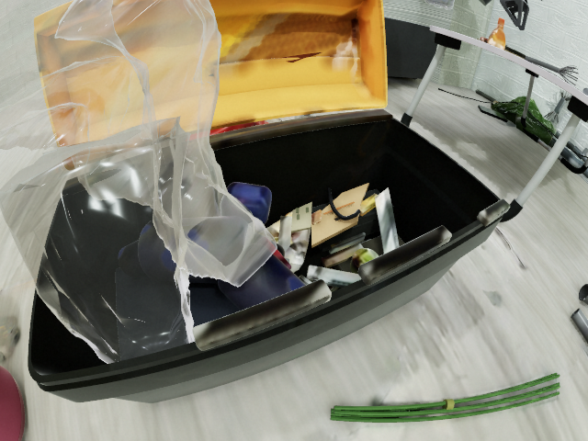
Quick sanity check: the green sticks at (356, 412) more than 10 cm out from the camera? Answer yes or no.
=> Yes
Could you check which is nearer to the camera, the tan packet at (331, 224) or the green plastic bag at (532, 128)?
=> tan packet
Judge whether the spot at (367, 43) lies more than 14 cm away from the camera. Answer yes or no.
=> Yes
which of the silvery white strip at (388, 225) and the spot at (420, 94) does the camera see from farther away
=> spot at (420, 94)
How far does the spot at (459, 80) lie from the point of view of this shot in cm?
=> 99.8
